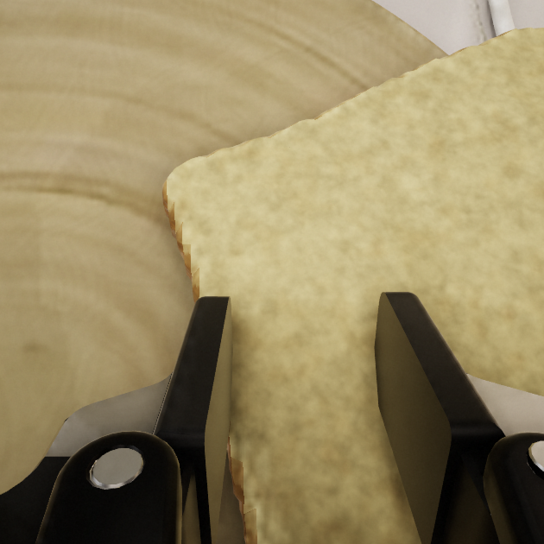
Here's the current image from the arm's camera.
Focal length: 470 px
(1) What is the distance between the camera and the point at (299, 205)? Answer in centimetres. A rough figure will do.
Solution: Its depth is about 10 centimetres.
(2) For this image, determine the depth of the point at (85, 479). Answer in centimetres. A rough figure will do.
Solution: Estimated at 4 centimetres.
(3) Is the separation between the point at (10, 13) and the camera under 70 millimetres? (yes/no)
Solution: no
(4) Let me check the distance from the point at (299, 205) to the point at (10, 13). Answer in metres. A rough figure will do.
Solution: Straight line: 0.11 metres.
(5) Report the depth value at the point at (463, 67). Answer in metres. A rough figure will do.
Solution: Maybe 0.12 metres.
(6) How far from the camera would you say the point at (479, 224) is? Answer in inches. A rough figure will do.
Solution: It's 4 inches away.
